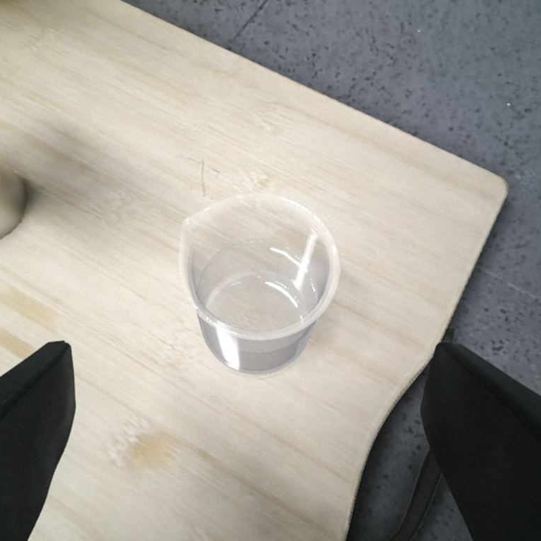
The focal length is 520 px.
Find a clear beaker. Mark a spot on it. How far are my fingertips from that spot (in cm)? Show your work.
Where the fingertips would meet: pixel (254, 370), depth ≈ 12.5 cm
Clear beaker: pixel (253, 270), depth ≈ 18.6 cm
Ahead = object depth - fingertip depth = 18.6 - 12.5 = 6.1 cm
Right of the fingertips ≈ 0.0 cm
Down from the fingertips ≈ -2.4 cm
Total distance = √(ahead² + right² + down²) = √(6.1² + 0.0² + (-2.4)²) = 6.6 cm
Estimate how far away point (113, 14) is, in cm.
28.0
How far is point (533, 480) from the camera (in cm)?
8.2
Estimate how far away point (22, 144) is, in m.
0.244
